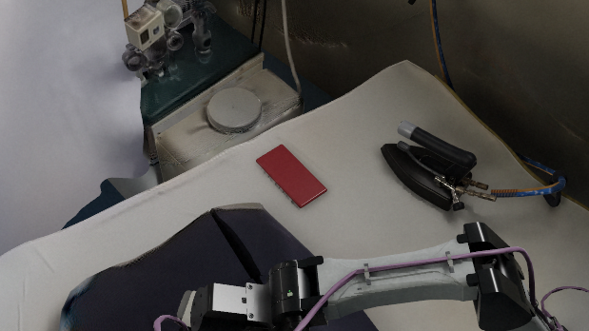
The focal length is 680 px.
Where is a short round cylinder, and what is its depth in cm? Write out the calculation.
Pixel: (229, 109)
Edges: (207, 110), (262, 110)
Size in pixels = 262 - 207 = 55 px
Physical size: about 13.1 cm
Distance from the camera = focal length * physical size / size in pixels = 680 * 13.1 / 55 = 162.0 cm
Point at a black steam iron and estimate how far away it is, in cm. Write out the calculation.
Pixel: (434, 178)
Edges: (392, 143), (492, 201)
Size in pixels = sqrt((492 - 392)^2 + (201 - 143)^2) = 116 px
Physical size: about 23.8 cm
Distance from the camera = focal length * physical size / size in pixels = 680 * 23.8 / 116 = 139.5 cm
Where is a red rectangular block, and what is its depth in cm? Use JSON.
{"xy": [296, 179], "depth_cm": 137.5}
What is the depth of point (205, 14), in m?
1.608
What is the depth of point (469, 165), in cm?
128.9
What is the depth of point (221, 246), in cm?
113.8
